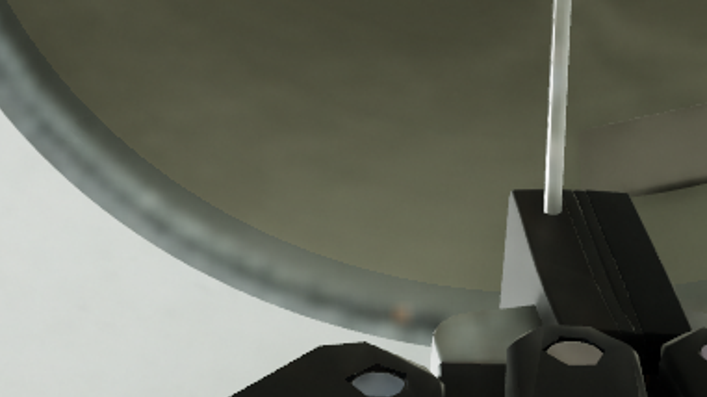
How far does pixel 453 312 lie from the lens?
214 mm

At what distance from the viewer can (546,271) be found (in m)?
0.15

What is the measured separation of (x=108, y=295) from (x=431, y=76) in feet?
0.71

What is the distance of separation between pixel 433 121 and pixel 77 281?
22.1 centimetres

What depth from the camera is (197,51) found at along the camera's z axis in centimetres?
22.2

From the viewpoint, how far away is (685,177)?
228 mm

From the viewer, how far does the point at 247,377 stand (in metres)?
0.47

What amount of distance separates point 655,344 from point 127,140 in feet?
0.30

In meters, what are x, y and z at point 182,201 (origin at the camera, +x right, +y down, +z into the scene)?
(-0.025, 0.000, 0.201)

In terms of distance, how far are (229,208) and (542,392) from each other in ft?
0.32

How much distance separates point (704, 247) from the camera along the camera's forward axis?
21.9 centimetres

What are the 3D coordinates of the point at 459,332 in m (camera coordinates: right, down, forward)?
(0.010, 0.013, 0.139)

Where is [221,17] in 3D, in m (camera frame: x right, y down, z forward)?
(-0.022, -0.031, 0.232)

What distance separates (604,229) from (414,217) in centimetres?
7.2

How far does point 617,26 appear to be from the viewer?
0.26m

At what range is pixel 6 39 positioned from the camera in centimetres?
17.8

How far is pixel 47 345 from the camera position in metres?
0.46
